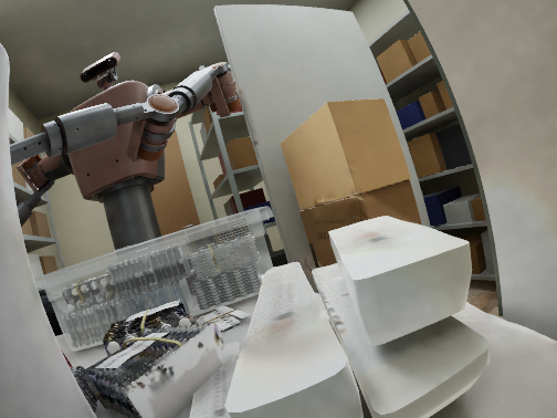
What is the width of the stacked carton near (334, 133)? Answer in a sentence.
I'd put it at 11.1 inches.
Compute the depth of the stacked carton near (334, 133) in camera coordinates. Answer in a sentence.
It's roughly 32.2 inches from the lens.
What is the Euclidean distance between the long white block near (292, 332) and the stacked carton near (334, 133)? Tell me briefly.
Approximately 31.6 inches.
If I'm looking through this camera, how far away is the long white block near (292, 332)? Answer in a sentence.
It's about 3.3 inches away.
